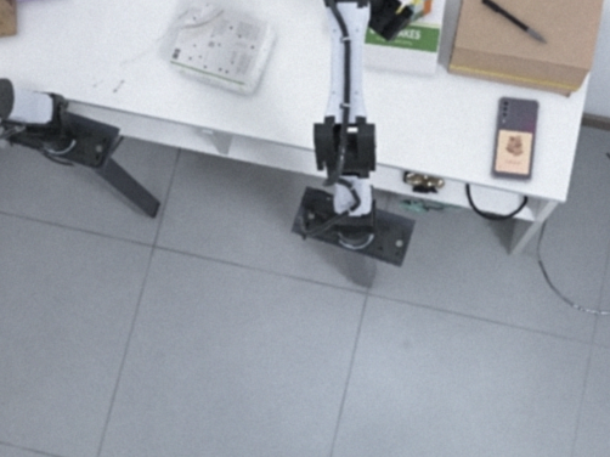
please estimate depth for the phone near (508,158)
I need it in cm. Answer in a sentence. The scene depth at the phone near (508,158) is 183 centimeters.
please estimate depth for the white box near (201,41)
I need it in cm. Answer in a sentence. The scene depth at the white box near (201,41) is 187 centimeters.
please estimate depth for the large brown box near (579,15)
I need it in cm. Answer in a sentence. The scene depth at the large brown box near (579,15) is 173 centimeters.
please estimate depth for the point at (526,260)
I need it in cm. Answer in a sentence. The scene depth at the point at (526,260) is 250 centimeters.
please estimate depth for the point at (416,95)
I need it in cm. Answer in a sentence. The scene depth at the point at (416,95) is 188 centimeters.
